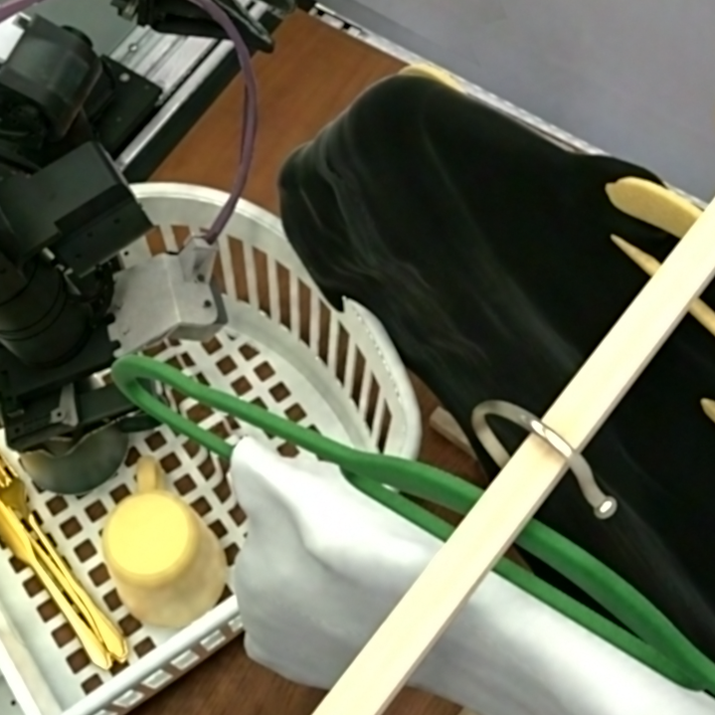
Q1. I'm trying to figure out how much farther back the gold utensil @ x=21, y=545 is than the spot at pixel x=38, y=181. Any idea?
A1. Approx. 23.4cm.

Q2. What's the depth to the green hanger @ x=584, y=571?
A2. Approx. 43.2cm.

Q3. Work out how far the spot at pixel x=146, y=198 is from the camera's viewpoint.
A3. Approx. 90.6cm.

Q4. Tell me the distance between the camera and the spot at pixel x=523, y=238.
A4. Approx. 58.7cm.

Q5. For this image, determine the depth of the spot at pixel x=296, y=138.
A5. Approx. 110.8cm.

